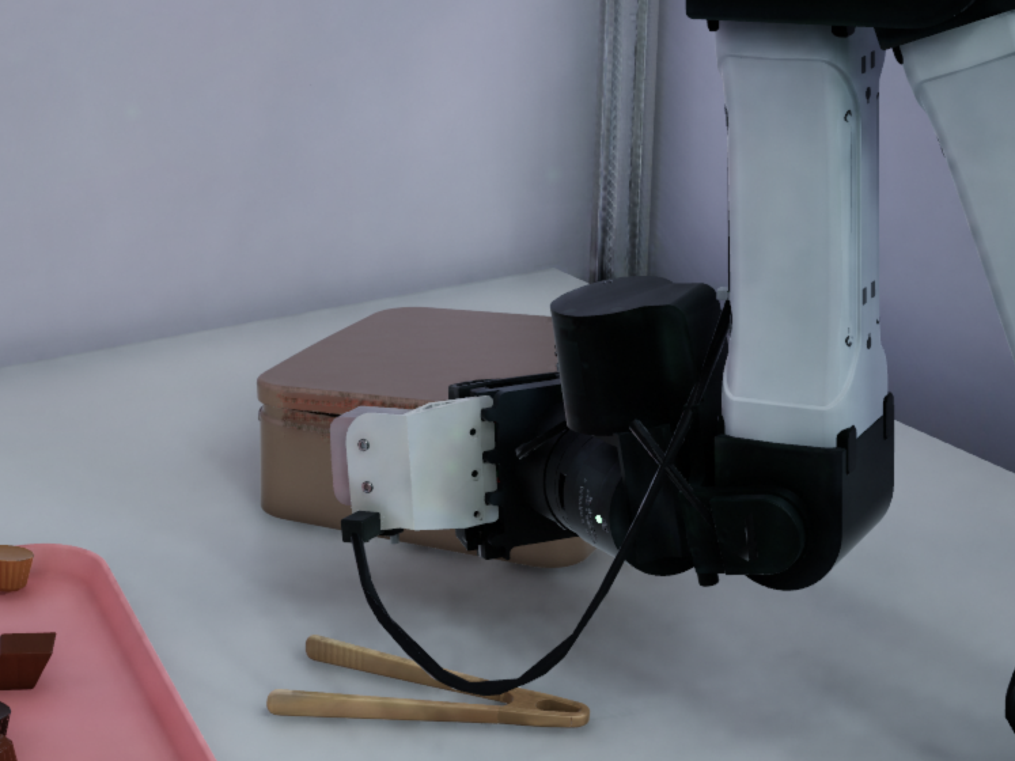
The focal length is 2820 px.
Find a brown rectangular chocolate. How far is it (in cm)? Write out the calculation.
Pixel: (25, 670)
Edges: (19, 633), (19, 689)
Size in the image = 689 - 633 = 56 px
Physical size ≈ 2.6 cm
Distance = focal length × physical size / size in the image = 2820 × 2.6 / 56 = 130.9 cm
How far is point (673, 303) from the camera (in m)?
1.184
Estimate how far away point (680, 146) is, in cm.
188.9
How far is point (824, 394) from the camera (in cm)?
114.9
